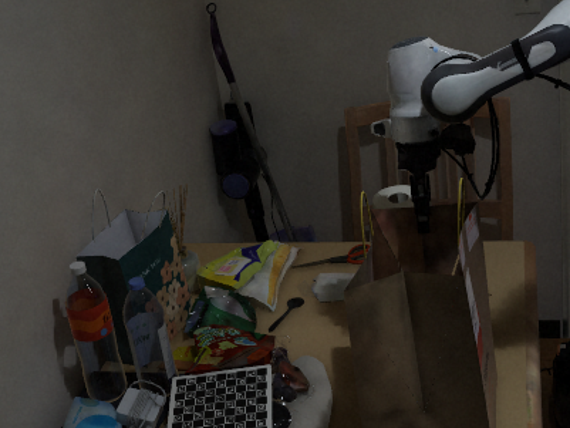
### What's the depth of the brown bag located at 400,320 in this frame?
1.75 m

### which one is more distant the clear bottle located at 85,309 or point 553,302
point 553,302

### How far into the scene is point 105,231, counting from the camera?
2.25 m

### Looking at this photo, what's the depth of point 148,101?
2.61 m

### The white charger cable located at 142,405 is how far from the camera?
2.05 m

